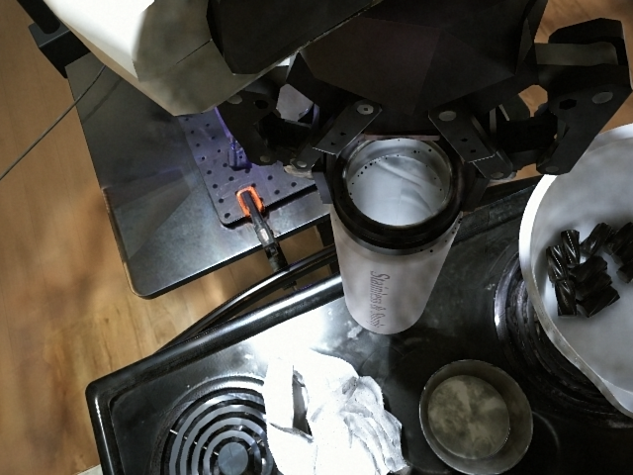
How much farther the small steel bowl @ (x=471, y=403) is than point (x=494, y=8) from the camera: 43.5 centimeters.
Between the white cloth @ (x=346, y=436) and point (x=607, y=289), the lens is nearest to the white cloth @ (x=346, y=436).
Point (x=465, y=121) is at a depth of 17.2 centimeters.
